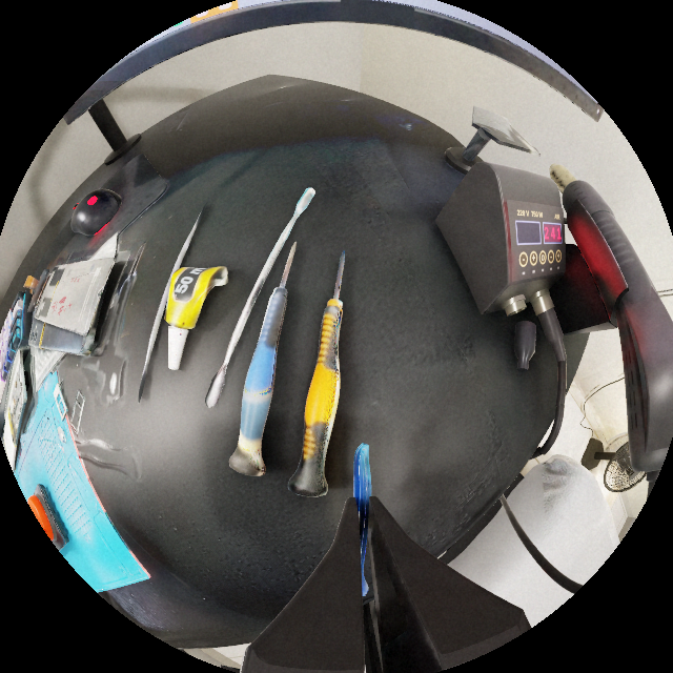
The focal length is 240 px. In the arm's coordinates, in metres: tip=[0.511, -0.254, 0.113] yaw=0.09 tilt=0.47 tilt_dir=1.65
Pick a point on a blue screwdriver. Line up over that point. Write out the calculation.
Blue screwdriver: pixel (268, 338)
Spot straight below the gripper: (355, 483)
Gap right in the picture ≈ -0.045 m
Gap up in the picture ≈ 0.078 m
Picture right, in the arm's axes = (cos(yaw), sin(yaw)) = (cos(0.09), sin(0.09)) = (0.996, 0.090)
Picture up, in the arm's axes = (-sin(yaw), cos(yaw)) = (-0.090, 0.996)
Move = gap right × picture right + gap up × picture up = -0.045 × (0.996, 0.090) + 0.078 × (-0.090, 0.996) = (-0.052, 0.074) m
Target = tip + move = (0.511, -0.254) + (-0.052, 0.074) = (0.459, -0.180) m
Length of the move = √((-0.052)² + 0.074²) = 0.090 m
Lined up to begin with (within 0.02 m)? 0.090 ≥ 0.02, so no
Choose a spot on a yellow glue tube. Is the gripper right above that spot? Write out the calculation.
Yellow glue tube: pixel (190, 296)
Spot straight below the gripper: (355, 483)
Gap right in the picture ≈ -0.094 m
Gap up in the picture ≈ 0.101 m
Picture right, in the arm's axes = (cos(yaw), sin(yaw)) = (cos(0.09), sin(0.09)) = (0.996, 0.090)
Picture up, in the arm's axes = (-sin(yaw), cos(yaw)) = (-0.090, 0.996)
Move = gap right × picture right + gap up × picture up = -0.094 × (0.996, 0.090) + 0.101 × (-0.090, 0.996) = (-0.103, 0.092) m
Target = tip + move = (0.511, -0.254) + (-0.103, 0.092) = (0.408, -0.162) m
Length of the move = √((-0.103)² + 0.092²) = 0.138 m
Lined up (within 0.02 m)? 0.138 ≥ 0.02, so no
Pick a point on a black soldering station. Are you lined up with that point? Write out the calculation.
Black soldering station: pixel (506, 226)
Spot straight below the gripper: (355, 483)
Gap right in the picture ≈ 0.079 m
Gap up in the picture ≈ 0.127 m
Picture right, in the arm's axes = (cos(yaw), sin(yaw)) = (cos(0.09), sin(0.09)) = (0.996, 0.090)
Picture up, in the arm's axes = (-sin(yaw), cos(yaw)) = (-0.090, 0.996)
Move = gap right × picture right + gap up × picture up = 0.079 × (0.996, 0.090) + 0.127 × (-0.090, 0.996) = (0.067, 0.134) m
Target = tip + move = (0.511, -0.254) + (0.067, 0.134) = (0.578, -0.120) m
Length of the move = √(0.067² + 0.134²) = 0.150 m
Lined up (within 0.02 m)? 0.150 ≥ 0.02, so no
